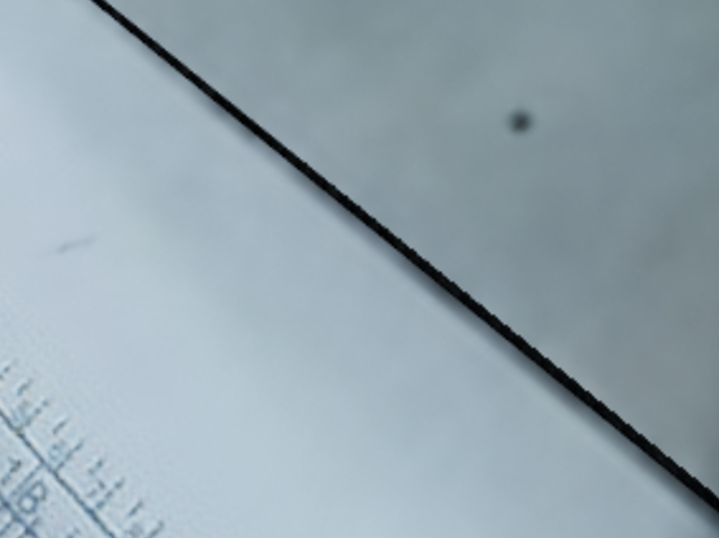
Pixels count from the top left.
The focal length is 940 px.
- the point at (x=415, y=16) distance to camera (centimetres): 17.1
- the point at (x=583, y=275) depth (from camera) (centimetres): 15.1
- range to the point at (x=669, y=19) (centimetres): 16.2
